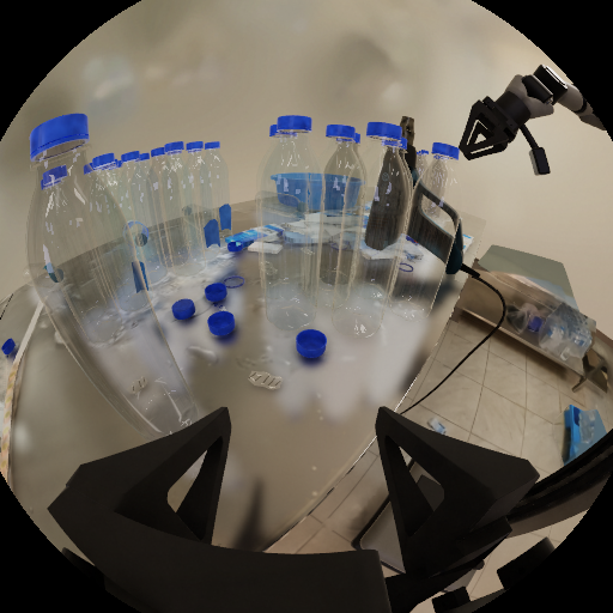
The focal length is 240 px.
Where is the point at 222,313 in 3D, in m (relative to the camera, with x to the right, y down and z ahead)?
(-0.094, 0.007, 0.255)

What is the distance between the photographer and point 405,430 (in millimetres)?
74

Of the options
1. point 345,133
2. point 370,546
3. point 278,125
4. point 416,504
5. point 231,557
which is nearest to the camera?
point 231,557

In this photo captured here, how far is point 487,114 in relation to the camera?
0.181 metres

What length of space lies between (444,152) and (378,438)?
9.39 inches

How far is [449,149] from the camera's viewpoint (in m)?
0.163

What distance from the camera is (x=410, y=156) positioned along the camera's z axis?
1.076 feet

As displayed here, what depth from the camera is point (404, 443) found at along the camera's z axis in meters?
0.074

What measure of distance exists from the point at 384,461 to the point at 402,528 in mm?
33

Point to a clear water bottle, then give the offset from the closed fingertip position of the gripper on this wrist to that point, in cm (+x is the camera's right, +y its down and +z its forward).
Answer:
(62,250), offset (-8.5, -7.4, -5.3)

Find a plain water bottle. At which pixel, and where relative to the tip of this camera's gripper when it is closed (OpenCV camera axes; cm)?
(184, 186), offset (-16.1, -21.5, 15.9)

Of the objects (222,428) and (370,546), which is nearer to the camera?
(222,428)

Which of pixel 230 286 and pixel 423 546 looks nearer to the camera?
pixel 423 546

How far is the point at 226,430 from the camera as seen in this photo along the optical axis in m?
0.097

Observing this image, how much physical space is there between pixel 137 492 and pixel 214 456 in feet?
0.183

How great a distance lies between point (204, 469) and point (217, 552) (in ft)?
0.221

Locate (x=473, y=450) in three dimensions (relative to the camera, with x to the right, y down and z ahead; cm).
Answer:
(4.8, 4.1, 4.8)

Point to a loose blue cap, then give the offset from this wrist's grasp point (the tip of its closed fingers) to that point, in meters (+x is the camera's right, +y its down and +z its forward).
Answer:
(316, 341), offset (0.011, -0.019, 0.132)

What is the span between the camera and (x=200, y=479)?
0.074 meters

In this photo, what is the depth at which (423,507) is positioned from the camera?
0.064 meters
